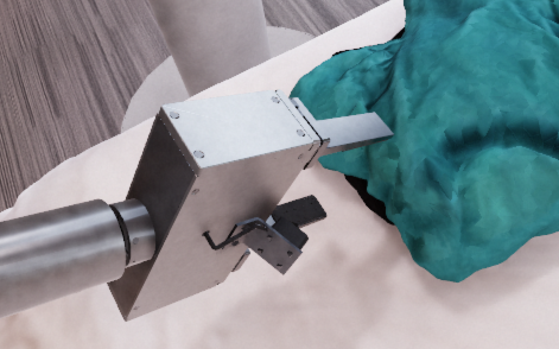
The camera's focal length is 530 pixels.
Input: Of the spot at pixel <29, 51> and the spot at pixel <56, 348>, which is a longer way from the camera?
Output: the spot at pixel <29, 51>
Input: Estimate depth: the spot at pixel <486, 121>.
Output: approx. 42.3 cm
Input: Any idea how far the spot at pixel <56, 348> is from the spot at pixel <312, 298>?
Output: approx. 25.7 cm
Input: What's the distance from my viewpoint to the spot at pixel <312, 298>?
Output: approx. 51.1 cm
Input: I wonder if the spot at pixel <70, 6> is further away from the camera than the spot at pixel <107, 255>.
Output: yes
